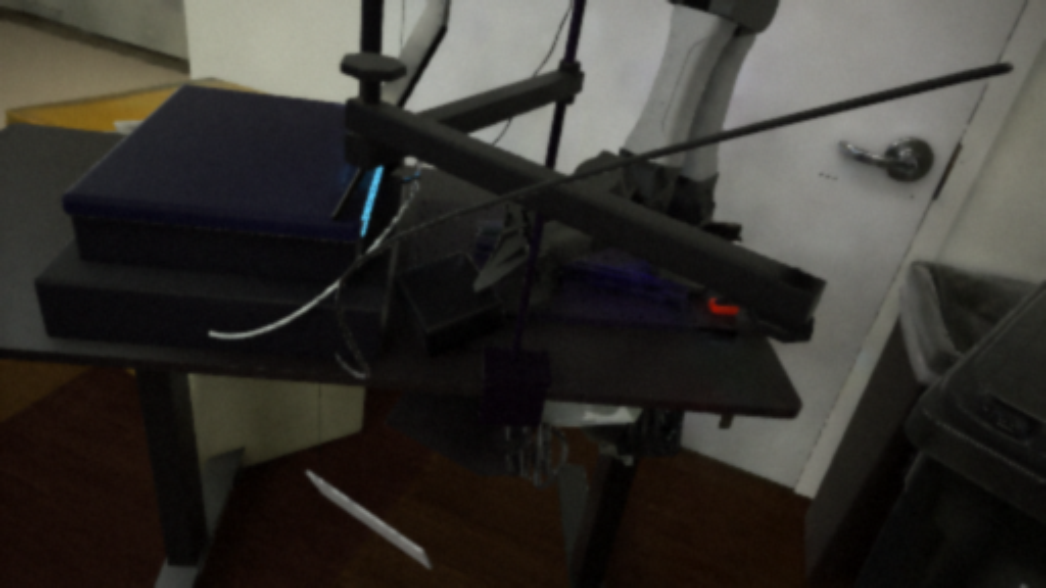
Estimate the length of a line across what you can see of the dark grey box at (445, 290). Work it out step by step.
True size ~ 11.7 cm
Opposite edges: (433, 261), (467, 345)
Size in the image = sqrt((467 - 433)**2 + (345 - 261)**2) = 91 px
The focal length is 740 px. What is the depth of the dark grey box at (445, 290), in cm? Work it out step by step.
Depth = focal length * true size / size in the image = 740 * 11.7 / 91 = 95.1 cm
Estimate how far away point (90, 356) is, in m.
0.809
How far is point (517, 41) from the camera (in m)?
1.657
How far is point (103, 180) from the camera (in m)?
0.787
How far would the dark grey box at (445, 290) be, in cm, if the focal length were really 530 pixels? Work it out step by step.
Depth = focal length * true size / size in the image = 530 * 11.7 / 91 = 68.1 cm
